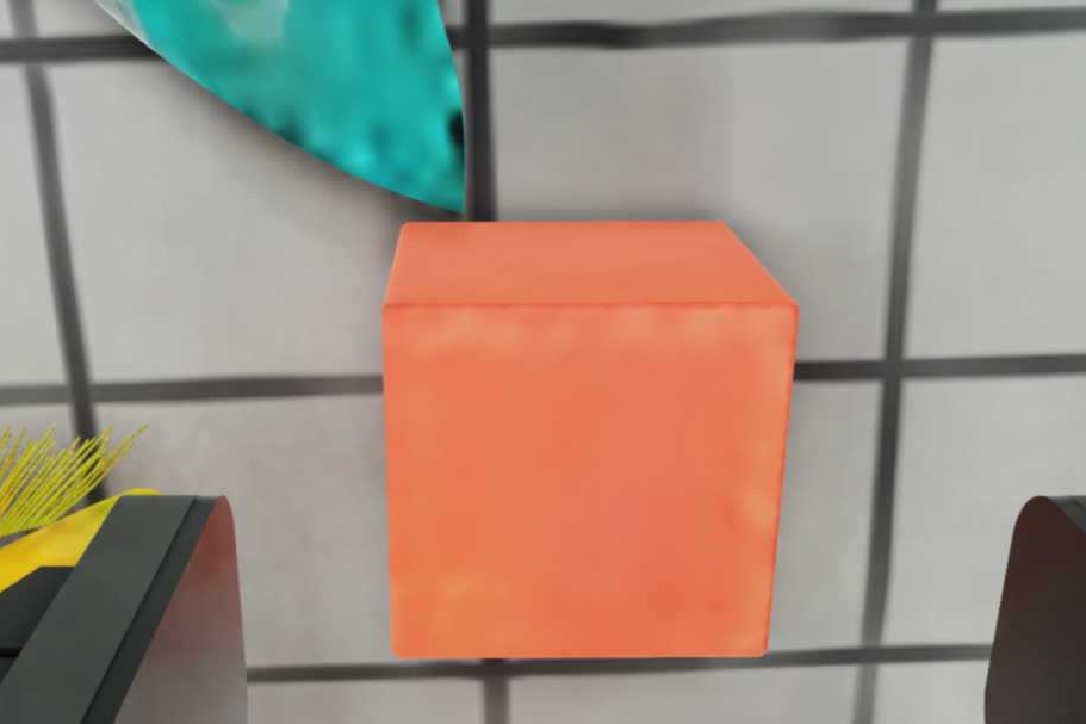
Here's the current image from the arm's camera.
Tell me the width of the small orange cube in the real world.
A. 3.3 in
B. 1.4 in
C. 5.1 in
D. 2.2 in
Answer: B
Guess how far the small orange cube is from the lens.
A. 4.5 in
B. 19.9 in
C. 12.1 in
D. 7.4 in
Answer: A
